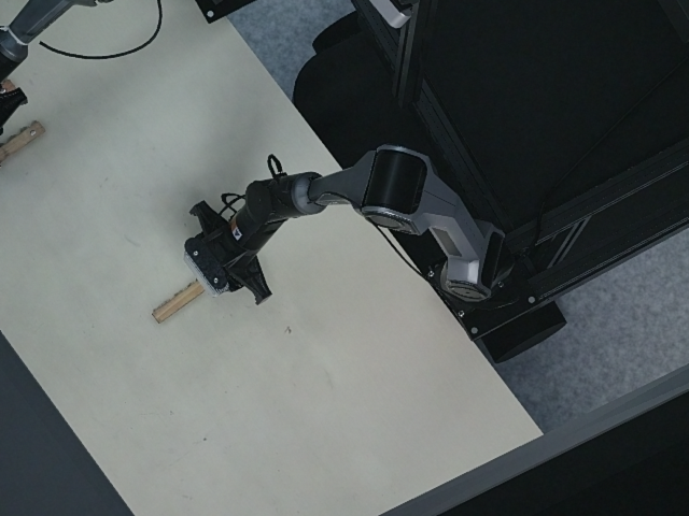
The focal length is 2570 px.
The nearer to the camera, of point [204, 149] and point [646, 303], is point [204, 149].
The light wooden stick near [8, 148] appears at a camera distance of 364 cm.
From the viewpoint of this photo, point [454, 96] is 374 cm away.
In the depth comparison of point [626, 450] and point [19, 172], the closer one is point [626, 450].
Measured in 3D, the distance from point [454, 96] to the light wooden stick near [8, 148] is 65 cm.
The estimated distance from point [626, 450] to point [19, 172] is 183 cm.
As far as I can tell, point [529, 289] is 364 cm from the camera.
A straight line from point [204, 149] to point [6, 285] would be 34 cm long.
